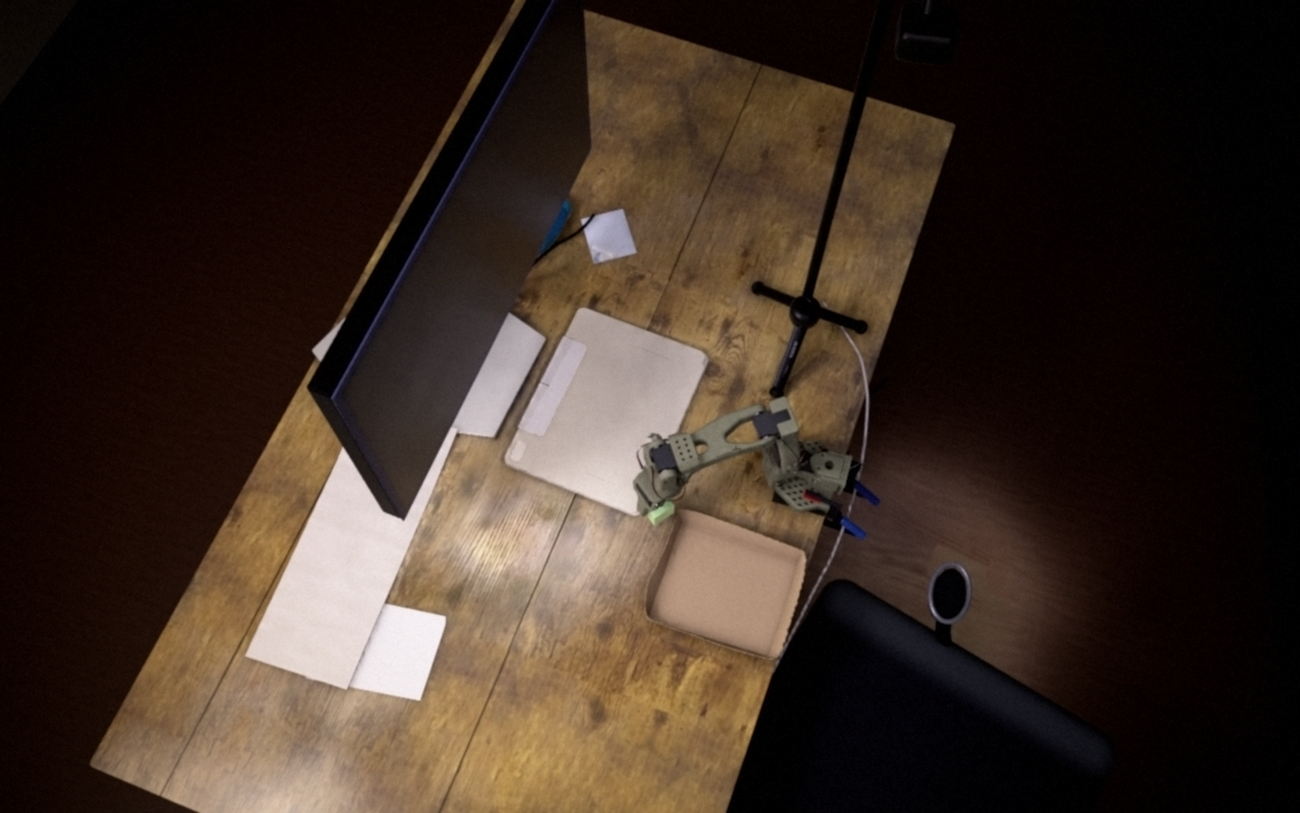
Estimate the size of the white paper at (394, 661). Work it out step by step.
Real span ≈ 11.6 cm
Opposite edges: (384, 692), (412, 609)
Apparent span = sqrt((412 - 384)^2 + (692 - 609)^2) = 88 px
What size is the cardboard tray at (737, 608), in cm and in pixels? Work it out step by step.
Real span ≈ 19.9 cm
Opposite edges: (658, 561), (794, 608)
Apparent span = sqrt((794 - 658)^2 + (608 - 561)^2) = 144 px
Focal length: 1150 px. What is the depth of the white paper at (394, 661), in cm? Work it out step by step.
Distance from the camera = focal length * real span / apparent span = 1150 * 11.6 / 88 = 151.6 cm
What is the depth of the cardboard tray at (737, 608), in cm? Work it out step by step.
Distance from the camera = focal length * real span / apparent span = 1150 * 19.9 / 144 = 158.9 cm
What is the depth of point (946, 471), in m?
2.33
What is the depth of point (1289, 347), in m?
2.31
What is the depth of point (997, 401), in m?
2.40
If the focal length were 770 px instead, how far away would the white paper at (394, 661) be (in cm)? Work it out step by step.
Distance from the camera = focal length * real span / apparent span = 770 * 11.6 / 88 = 101.5 cm
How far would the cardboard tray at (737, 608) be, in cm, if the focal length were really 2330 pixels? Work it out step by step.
Distance from the camera = focal length * real span / apparent span = 2330 * 19.9 / 144 = 322.0 cm
